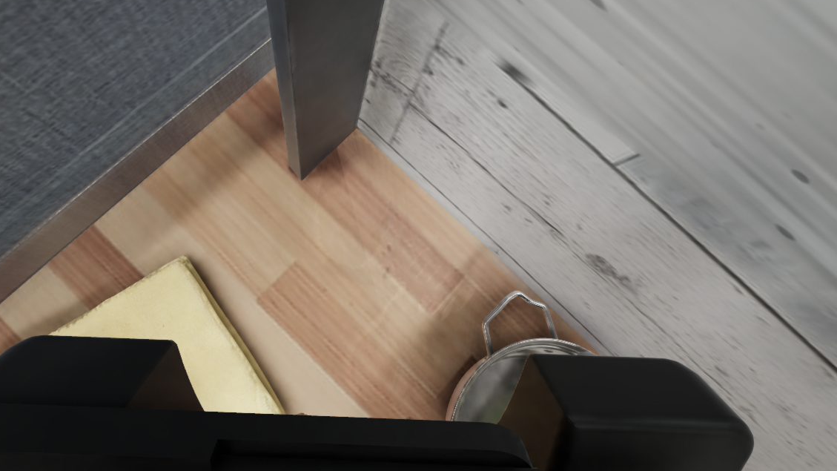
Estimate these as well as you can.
[request] left/right distance from the fingertips to the point at (350, 341)
[reply] left: 0.2 inches
[request] how far is the point at (240, 291) in front of gripper along the direction its pointing
[reply] 2.9 inches
[request] Along the approach direction, how far is the point at (350, 341) past the fingertips?
[reply] 2.6 inches
[request] how far do the fingers have to go forward to get to the point at (176, 282)
[reply] 2.5 inches
[request] Where do I need to move, side to side and up and down, to be pointing at the point at (240, 291)?
[reply] left: 2.5 inches, up: 0.3 inches
[request] how far to strafe and how far to raise or lower to aim at the point at (176, 282)
[reply] left: 3.5 inches, up: 0.8 inches
